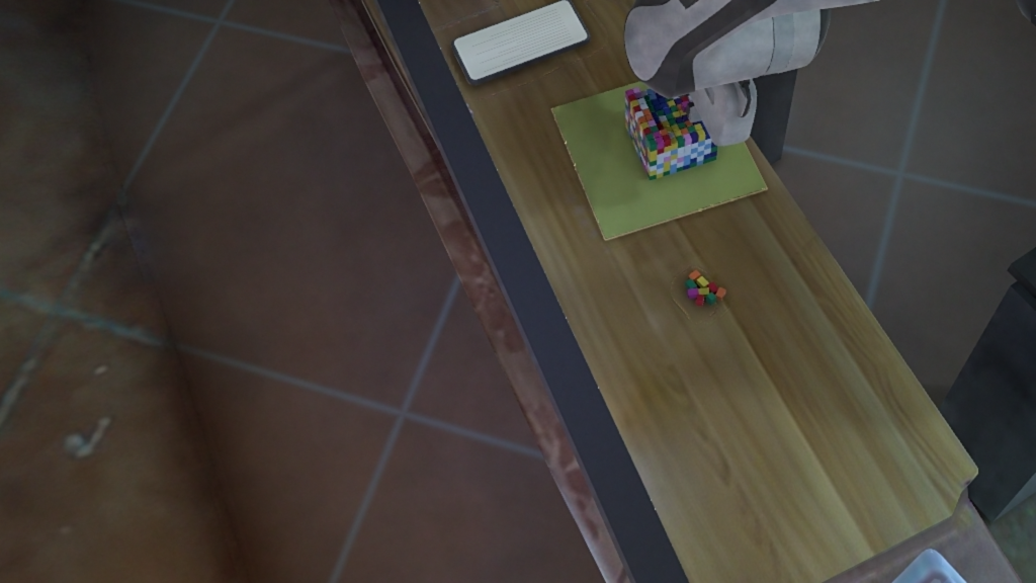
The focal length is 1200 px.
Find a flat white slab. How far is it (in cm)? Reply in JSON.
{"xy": [487, 45], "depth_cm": 145.5}
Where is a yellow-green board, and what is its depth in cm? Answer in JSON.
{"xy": [596, 157], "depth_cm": 137.0}
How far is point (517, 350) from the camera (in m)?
1.281
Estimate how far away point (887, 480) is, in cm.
116.7
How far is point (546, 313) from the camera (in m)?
0.861
